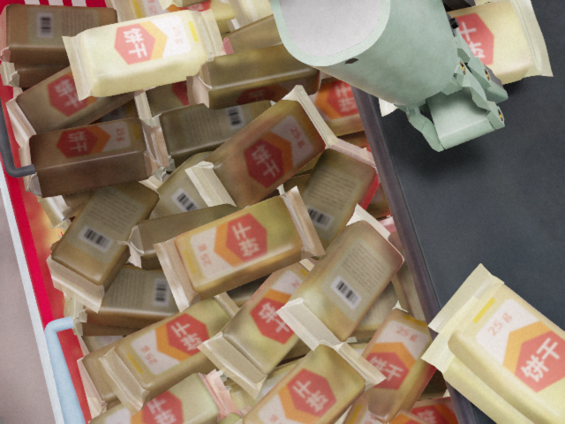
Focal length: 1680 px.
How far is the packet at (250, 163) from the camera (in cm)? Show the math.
True size ~ 8.6 cm
Opposite edges: (204, 199), (318, 112)
Size in the image = sqrt((318 - 204)**2 + (199 - 112)**2) = 143 px
Depth = focal length * true size / size in the image = 1680 * 8.6 / 143 = 101.0 cm
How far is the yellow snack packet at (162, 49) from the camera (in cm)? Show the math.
True size ~ 9.1 cm
Opposite edges: (71, 68), (221, 37)
Size in the image = sqrt((221 - 71)**2 + (68 - 37)**2) = 153 px
Depth = focal length * true size / size in the image = 1680 * 9.1 / 153 = 99.9 cm
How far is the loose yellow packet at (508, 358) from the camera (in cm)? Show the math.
True size ~ 4.0 cm
Opposite edges: (487, 385), (544, 316)
Size in the image = sqrt((544 - 487)**2 + (385 - 316)**2) = 89 px
Depth = focal length * true size / size in the image = 1680 * 4.0 / 89 = 75.5 cm
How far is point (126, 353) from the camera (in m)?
0.922
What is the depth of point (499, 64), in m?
0.789
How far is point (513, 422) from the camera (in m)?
0.758
